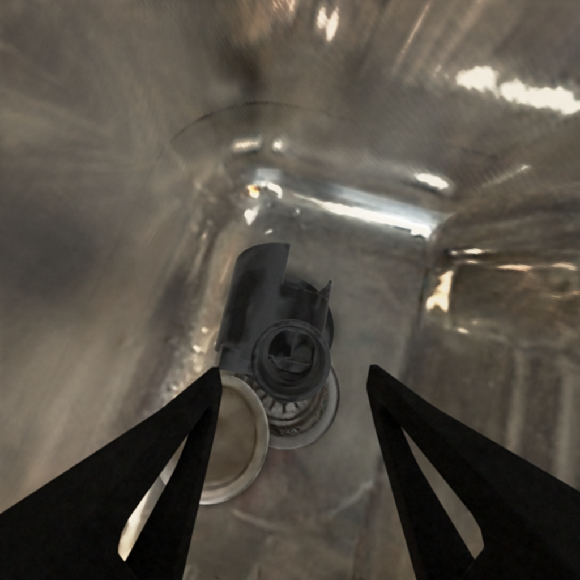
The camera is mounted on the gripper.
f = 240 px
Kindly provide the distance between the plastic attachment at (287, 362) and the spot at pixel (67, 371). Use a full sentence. The Euclidean distance from the plastic attachment at (287, 362) to the spot at pixel (67, 371) measures 13.4 centimeters.
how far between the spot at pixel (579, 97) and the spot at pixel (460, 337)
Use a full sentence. The Euclidean distance from the spot at pixel (579, 97) to the spot at pixel (460, 337) measures 15.8 centimeters.
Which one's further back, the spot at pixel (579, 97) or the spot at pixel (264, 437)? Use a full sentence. Of the pair the spot at pixel (579, 97) and the spot at pixel (264, 437), the one farther out is the spot at pixel (264, 437).
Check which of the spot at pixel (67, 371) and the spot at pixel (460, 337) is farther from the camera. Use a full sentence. Of the two, the spot at pixel (67, 371) and the spot at pixel (460, 337), the farther is the spot at pixel (460, 337).
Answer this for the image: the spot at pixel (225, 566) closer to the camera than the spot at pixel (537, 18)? No
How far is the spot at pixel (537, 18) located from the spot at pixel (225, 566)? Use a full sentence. As the crow flies, the spot at pixel (537, 18) to the spot at pixel (225, 566) is 38.3 centimeters.
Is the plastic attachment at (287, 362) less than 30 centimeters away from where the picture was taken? Yes
